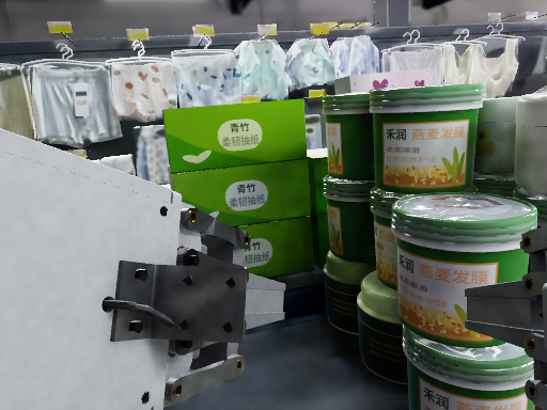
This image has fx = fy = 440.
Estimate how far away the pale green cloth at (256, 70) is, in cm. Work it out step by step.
Actual span ≈ 20.8 cm
Edges: (240, 71), (287, 69)
Span in the image = sqrt((287 - 240)^2 + (71 - 69)^2) = 47 px
Depth = focal length * actual span / span in the image = 440 * 20.8 / 47 = 194.7 cm
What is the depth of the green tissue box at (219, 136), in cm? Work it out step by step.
Actual span ≈ 18.8 cm
Edges: (165, 141), (305, 130)
Span in the image = sqrt((305 - 165)^2 + (141 - 130)^2) = 140 px
Depth = focal length * actual span / span in the image = 440 * 18.8 / 140 = 59.1 cm
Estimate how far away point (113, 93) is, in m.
1.750
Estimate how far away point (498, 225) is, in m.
0.275
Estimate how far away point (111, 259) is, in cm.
14.8
